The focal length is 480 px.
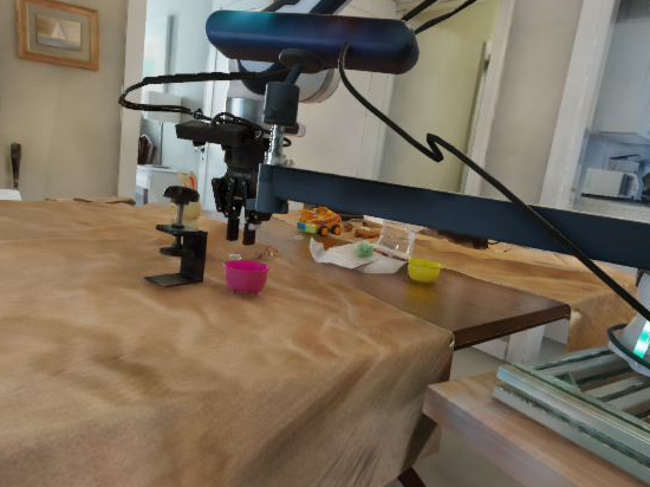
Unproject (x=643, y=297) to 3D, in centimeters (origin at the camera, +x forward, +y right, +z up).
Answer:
(59.3, 39.4, -6.6)

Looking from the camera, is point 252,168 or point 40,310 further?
point 252,168

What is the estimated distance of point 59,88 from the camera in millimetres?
2259

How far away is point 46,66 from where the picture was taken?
2.21 meters

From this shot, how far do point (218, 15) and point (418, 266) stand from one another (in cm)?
55.8

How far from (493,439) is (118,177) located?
2418 mm

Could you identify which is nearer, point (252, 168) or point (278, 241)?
point (252, 168)

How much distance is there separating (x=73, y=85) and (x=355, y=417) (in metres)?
2.37

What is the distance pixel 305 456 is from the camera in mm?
449

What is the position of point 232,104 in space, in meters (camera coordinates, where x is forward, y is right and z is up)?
(0.733, -0.141, 0.211)

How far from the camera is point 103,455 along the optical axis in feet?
1.02

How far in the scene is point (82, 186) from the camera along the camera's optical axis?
2407 mm

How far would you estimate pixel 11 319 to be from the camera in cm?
45.4

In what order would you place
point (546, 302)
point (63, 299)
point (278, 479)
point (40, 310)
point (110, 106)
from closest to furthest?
point (278, 479), point (40, 310), point (63, 299), point (546, 302), point (110, 106)

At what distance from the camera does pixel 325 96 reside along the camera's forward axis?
726 millimetres

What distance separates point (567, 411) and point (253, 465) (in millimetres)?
304

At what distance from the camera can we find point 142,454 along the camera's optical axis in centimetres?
32.4
